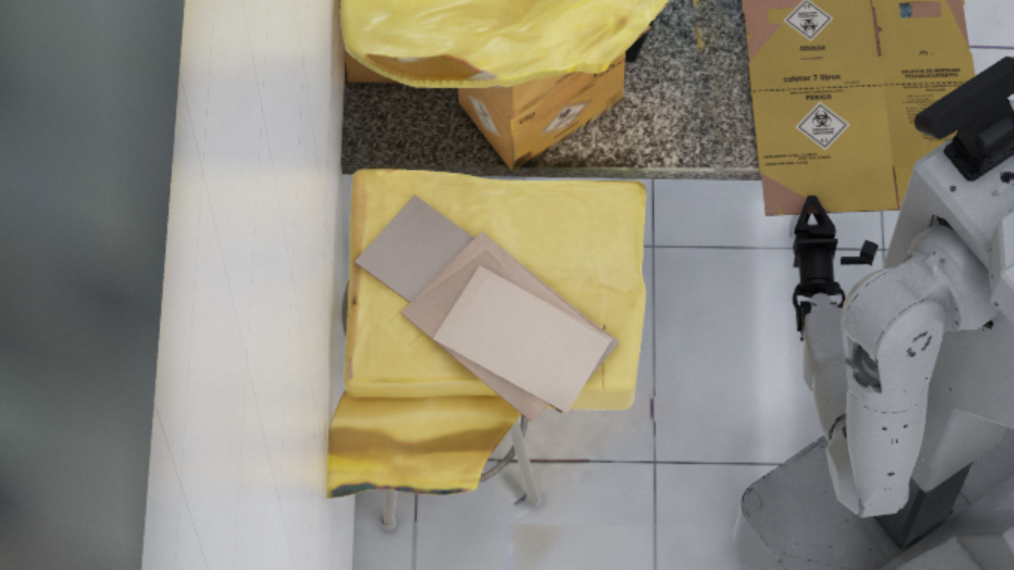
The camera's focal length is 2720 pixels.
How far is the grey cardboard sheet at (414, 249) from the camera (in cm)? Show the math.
Real size ≈ 12.0 cm
Opposite edges: (386, 225), (440, 272)
Apparent size = √((440 - 386)² + (272 - 225)²) = 72 px
Depth = focal length × real size / apparent size = 2720 × 12.0 / 72 = 453.3 cm
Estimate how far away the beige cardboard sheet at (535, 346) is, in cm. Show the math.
Real size ≈ 25.0 cm
Opposite edges: (455, 302), (589, 376)
Apparent size = √((589 - 455)² + (376 - 302)²) = 153 px
Depth = focal length × real size / apparent size = 2720 × 25.0 / 153 = 444.4 cm
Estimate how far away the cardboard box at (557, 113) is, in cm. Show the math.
Real size ≈ 25.1 cm
Opposite edges: (481, 130), (622, 100)
Apparent size = √((622 - 481)² + (130 - 100)²) = 144 px
Depth = focal length × real size / apparent size = 2720 × 25.1 / 144 = 474.1 cm
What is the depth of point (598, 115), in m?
4.664
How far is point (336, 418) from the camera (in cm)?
443.0
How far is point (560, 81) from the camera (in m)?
4.453
